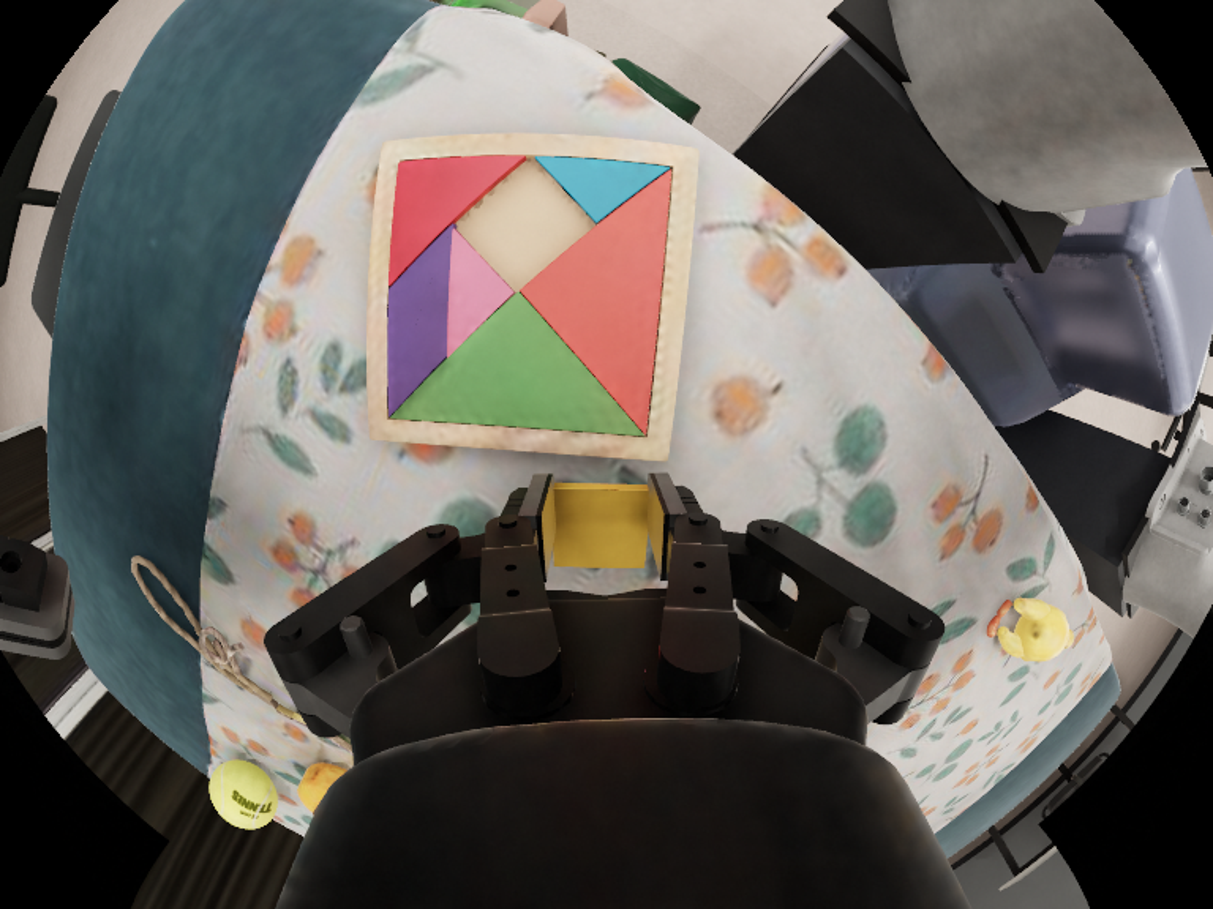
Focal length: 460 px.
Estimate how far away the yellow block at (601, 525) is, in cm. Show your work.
Physical size ≈ 3.3 cm
Edges: (555, 525), (647, 525)
Size in the image = 647 - 555 = 92 px
Depth = focal length × physical size / size in the image = 460 × 3.3 / 92 = 16.5 cm
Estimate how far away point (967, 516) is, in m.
0.198
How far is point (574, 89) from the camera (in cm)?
13.6
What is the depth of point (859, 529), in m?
0.196
